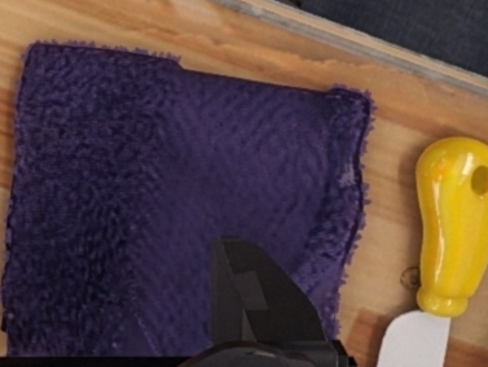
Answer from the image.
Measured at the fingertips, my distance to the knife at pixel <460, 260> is 0.115 metres.
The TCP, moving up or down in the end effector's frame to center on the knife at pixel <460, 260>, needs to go 0.015 metres down.
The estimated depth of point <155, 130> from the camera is 0.225 metres.
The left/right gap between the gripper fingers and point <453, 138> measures 0.101 metres right.
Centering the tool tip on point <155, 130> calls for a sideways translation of 0.013 metres right.
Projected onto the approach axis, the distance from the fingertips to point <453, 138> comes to 0.052 metres.
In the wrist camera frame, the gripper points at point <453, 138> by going up.
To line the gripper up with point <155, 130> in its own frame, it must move 0.025 metres up.
